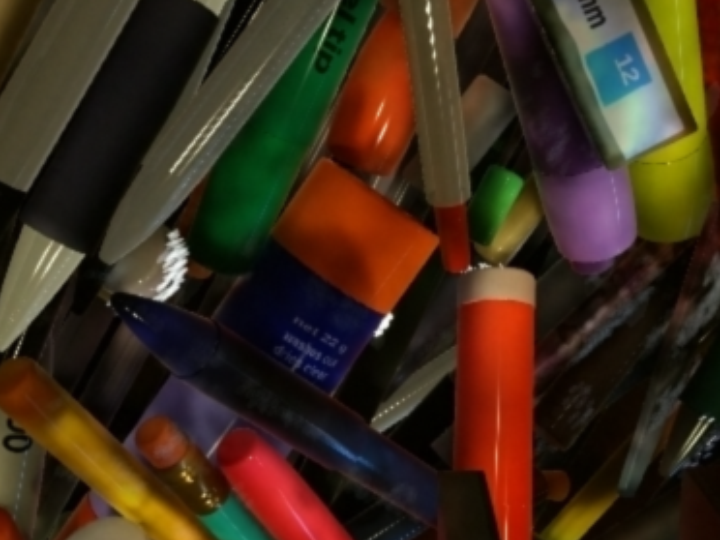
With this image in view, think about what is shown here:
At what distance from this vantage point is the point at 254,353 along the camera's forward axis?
181mm

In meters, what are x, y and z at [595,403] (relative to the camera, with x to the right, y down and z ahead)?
(0.049, 0.028, 0.232)

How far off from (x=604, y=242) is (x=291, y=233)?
6.1 centimetres

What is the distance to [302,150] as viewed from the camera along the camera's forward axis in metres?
0.193

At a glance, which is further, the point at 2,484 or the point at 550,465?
the point at 550,465

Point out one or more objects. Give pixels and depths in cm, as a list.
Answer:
- red tube (482,442): 21.6 cm

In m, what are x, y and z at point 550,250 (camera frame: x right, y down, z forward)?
(0.045, -0.005, 0.264)

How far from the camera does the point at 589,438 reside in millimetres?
298

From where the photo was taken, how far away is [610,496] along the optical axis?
0.270 m

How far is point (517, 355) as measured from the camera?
22.1cm

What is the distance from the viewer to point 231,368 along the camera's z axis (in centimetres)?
17.6

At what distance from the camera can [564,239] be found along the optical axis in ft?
0.712

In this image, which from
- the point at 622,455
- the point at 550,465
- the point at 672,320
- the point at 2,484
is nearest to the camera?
the point at 2,484

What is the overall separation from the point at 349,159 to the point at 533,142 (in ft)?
0.113

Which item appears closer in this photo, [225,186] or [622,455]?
[225,186]

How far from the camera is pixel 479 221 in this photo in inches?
8.66

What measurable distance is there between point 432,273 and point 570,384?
37mm

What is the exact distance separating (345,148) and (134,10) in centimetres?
6.2
